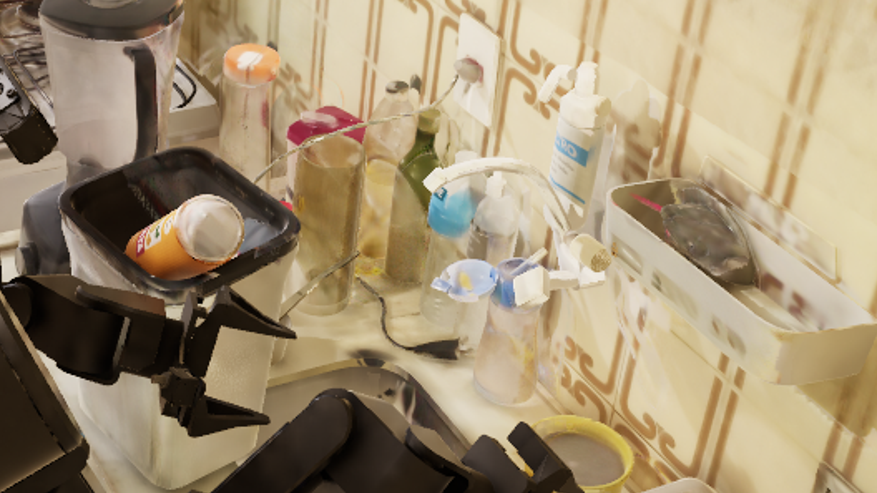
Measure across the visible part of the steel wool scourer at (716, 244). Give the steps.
Real size ≈ 10.2 cm
Endpoints: (676, 204), (753, 281)
Size in pixels = √((753 - 676)² + (281 - 204)²) = 109 px
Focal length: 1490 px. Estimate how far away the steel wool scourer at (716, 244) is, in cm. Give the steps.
Distance from the camera = focal length · real size / size in pixels = 1490 · 10.2 / 109 = 139.4 cm
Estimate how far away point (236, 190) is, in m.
1.570
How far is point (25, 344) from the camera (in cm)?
87.6
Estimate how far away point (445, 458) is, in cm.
108.1
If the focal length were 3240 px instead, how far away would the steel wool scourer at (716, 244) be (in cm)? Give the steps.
Distance from the camera = focal length · real size / size in pixels = 3240 · 10.2 / 109 = 303.2 cm
